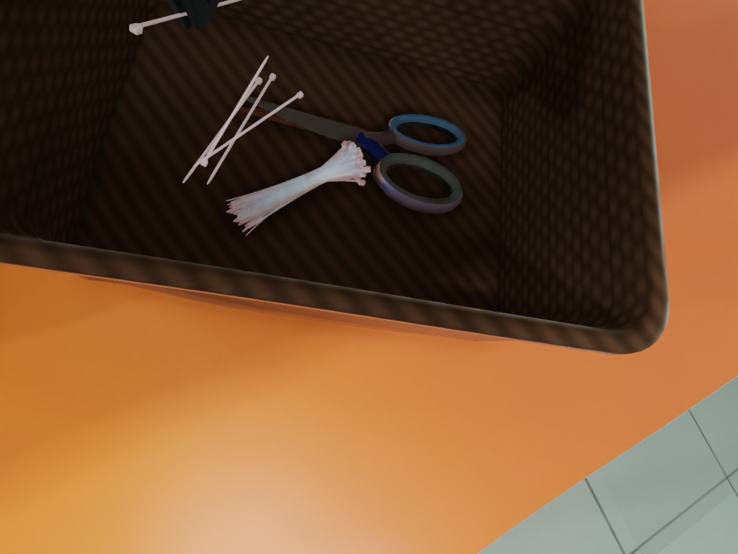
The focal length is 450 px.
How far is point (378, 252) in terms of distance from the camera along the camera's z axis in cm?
33.4

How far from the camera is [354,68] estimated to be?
371mm

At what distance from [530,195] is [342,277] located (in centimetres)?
15.0

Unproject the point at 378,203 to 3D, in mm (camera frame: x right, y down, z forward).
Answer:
(7, -56, 344)

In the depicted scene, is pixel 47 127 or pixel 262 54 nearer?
pixel 47 127

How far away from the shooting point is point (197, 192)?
1.034 feet

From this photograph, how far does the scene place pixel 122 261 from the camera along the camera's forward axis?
16.9 cm

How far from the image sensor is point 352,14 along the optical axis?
0.345 m

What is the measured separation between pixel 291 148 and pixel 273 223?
62 mm

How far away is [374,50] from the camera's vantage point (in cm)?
37.2

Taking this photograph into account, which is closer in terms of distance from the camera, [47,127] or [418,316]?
[418,316]

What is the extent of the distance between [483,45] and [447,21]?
0.038m

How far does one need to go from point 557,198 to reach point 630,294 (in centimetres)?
9.3

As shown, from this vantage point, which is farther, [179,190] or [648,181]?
[179,190]

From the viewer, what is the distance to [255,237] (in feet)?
1.037

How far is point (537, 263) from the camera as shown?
1.009ft

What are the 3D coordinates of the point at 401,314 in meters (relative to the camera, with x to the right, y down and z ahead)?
(0.013, 0.015, 0.188)
